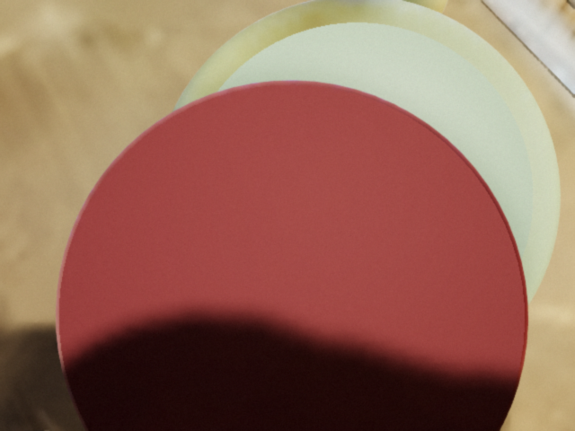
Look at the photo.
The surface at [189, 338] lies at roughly 7.9 cm from the camera.
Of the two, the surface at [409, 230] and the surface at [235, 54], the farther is the surface at [235, 54].
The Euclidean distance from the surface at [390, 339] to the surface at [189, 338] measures 3.8 cm.
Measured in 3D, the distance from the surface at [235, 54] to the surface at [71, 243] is 5.6 cm.
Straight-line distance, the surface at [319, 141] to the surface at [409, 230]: 2.3 cm.
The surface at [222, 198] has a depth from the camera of 7.8 cm.
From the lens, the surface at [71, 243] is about 7.9 cm away.
